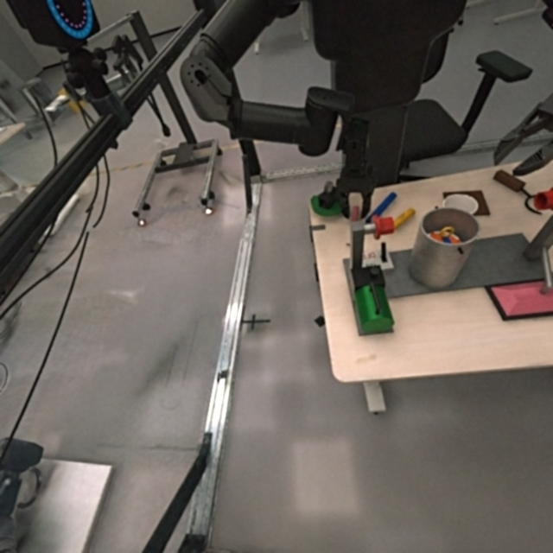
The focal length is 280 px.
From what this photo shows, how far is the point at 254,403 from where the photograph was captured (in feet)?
3.882

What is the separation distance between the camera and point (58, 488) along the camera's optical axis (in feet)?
3.634

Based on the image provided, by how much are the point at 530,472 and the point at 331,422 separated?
0.637 meters

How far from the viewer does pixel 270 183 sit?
2.075 metres

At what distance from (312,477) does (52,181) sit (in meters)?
1.167

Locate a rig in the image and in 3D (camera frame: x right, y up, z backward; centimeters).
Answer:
[473,265], at (47.8, 2.6, -66.6)

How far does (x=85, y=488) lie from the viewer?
42.80 inches

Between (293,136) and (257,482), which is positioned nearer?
(293,136)

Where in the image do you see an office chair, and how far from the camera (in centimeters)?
(426,117), 138.9 centimeters

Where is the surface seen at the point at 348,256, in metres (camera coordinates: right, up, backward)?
(0.201, 0.057, -0.768)

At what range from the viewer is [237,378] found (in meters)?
1.260

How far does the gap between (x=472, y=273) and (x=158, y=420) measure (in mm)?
1313

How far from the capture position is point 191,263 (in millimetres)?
1751

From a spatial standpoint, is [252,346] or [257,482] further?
[252,346]

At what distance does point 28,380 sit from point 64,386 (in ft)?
0.829

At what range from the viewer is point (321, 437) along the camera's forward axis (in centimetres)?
105.9

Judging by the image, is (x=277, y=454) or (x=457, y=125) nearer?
(x=277, y=454)

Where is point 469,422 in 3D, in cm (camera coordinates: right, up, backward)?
(69.6, -52.8, -99.2)

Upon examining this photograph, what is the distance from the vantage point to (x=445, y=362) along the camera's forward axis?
1.842 ft
